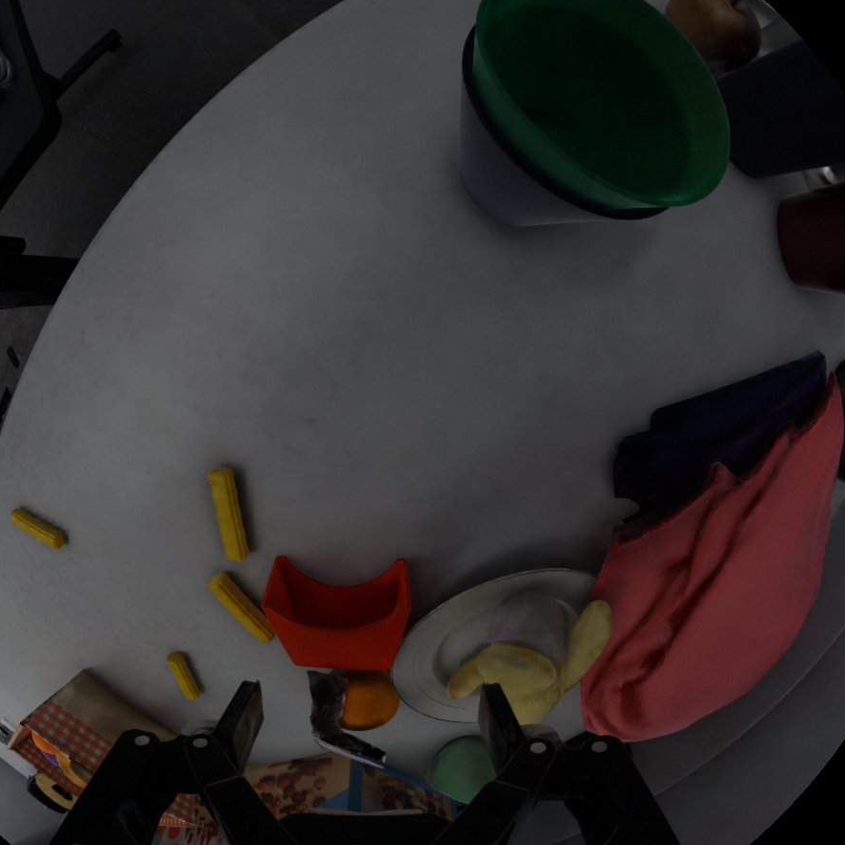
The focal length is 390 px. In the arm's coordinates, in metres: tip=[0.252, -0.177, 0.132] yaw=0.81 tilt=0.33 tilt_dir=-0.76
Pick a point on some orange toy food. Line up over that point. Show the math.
Orange toy food: at (375, 692)
Spot straight below the gripper: (372, 623)
Gap right in the image: about 0.000 m
Gap up in the image: about -0.069 m
Image right, in the arm's axes = (cos(yaw), sin(yaw)) = (cos(0.81), sin(0.81)) = (0.689, 0.724)
Image up, in the arm's axes = (-sin(yaw), cos(yaw)) = (-0.724, 0.689)
Move = gap right * image right + gap up * image up = 0.000 * (0.689, 0.724) + (-0.069) * (-0.724, 0.689) = (0.050, -0.048) m
Goal = tip + move = (0.252, -0.177) + (0.050, -0.048) = (0.302, -0.225) m
Length of the move = sqrt(0.050^2 + (-0.048)^2) = 0.069 m
Lined up before the move (within 0.02 m)? 0.069 >= 0.02, so no
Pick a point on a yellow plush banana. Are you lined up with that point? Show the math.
Yellow plush banana: at (536, 663)
Spot straight below the gripper: (372, 623)
Gap right in the image: about 0.080 m
Gap up in the image: about -0.011 m
Image right, in the arm's axes = (cos(yaw), sin(yaw)) = (cos(0.81), sin(0.81)) = (0.689, 0.724)
Image up, in the arm's axes = (-sin(yaw), cos(yaw)) = (-0.724, 0.689)
Move = gap right * image right + gap up * image up = 0.080 * (0.689, 0.724) + (-0.011) * (-0.724, 0.689) = (0.063, 0.050) m
Goal = tip + move = (0.252, -0.177) + (0.063, 0.050) = (0.315, -0.127) m
Length of the move = sqrt(0.063^2 + 0.050^2) = 0.080 m
Lined up (within 0.02 m)? 0.080 >= 0.02, so no
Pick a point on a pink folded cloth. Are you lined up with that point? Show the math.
Pink folded cloth: at (749, 592)
Spot straight below the gripper: (372, 623)
Gap right in the image: about 0.247 m
Gap up in the image: about -0.009 m (measured parallel to the ground, though from here the point appears above the landing spot)
Image right, in the arm's axes = (cos(yaw), sin(yaw)) = (cos(0.81), sin(0.81)) = (0.689, 0.724)
Image up, in the arm's axes = (-sin(yaw), cos(yaw)) = (-0.724, 0.689)
Move = gap right * image right + gap up * image up = 0.247 * (0.689, 0.724) + (-0.009) * (-0.724, 0.689) = (0.177, 0.173) m
Goal = tip + move = (0.252, -0.177) + (0.177, 0.173) = (0.429, -0.004) m
Length of the move = sqrt(0.177^2 + 0.173^2) = 0.248 m
Lined up (within 0.02 m)? 0.248 >= 0.02, so no
